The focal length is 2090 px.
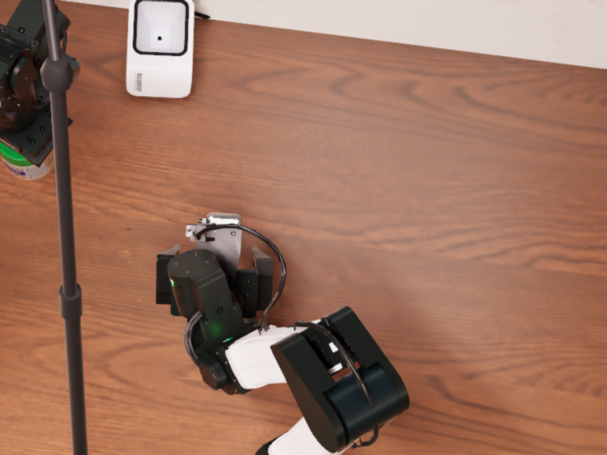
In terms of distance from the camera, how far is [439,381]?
2603mm

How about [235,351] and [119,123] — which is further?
[119,123]

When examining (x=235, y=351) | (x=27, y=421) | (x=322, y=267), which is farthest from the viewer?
(x=322, y=267)

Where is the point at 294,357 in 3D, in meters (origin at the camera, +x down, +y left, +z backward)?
(0.131, 0.009, -2.104)

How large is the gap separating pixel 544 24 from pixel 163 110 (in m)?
0.534

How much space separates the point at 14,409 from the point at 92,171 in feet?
1.214

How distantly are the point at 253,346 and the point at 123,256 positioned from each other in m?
0.470

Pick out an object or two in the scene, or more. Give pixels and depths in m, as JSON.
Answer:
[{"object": "white barcode scanner", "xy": [155, 26], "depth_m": 2.790}]

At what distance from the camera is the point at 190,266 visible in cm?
234.5

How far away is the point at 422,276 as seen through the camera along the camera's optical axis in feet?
8.828

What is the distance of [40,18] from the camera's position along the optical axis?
7.466ft

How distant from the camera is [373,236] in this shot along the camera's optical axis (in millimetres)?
2721

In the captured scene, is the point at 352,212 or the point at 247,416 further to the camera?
the point at 352,212

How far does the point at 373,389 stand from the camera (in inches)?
82.79

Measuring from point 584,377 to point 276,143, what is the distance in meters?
0.521

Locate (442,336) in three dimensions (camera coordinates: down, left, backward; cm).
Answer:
(13.7, -17.5, -264.1)

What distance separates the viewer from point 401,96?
112.57 inches

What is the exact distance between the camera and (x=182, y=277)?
2.329m
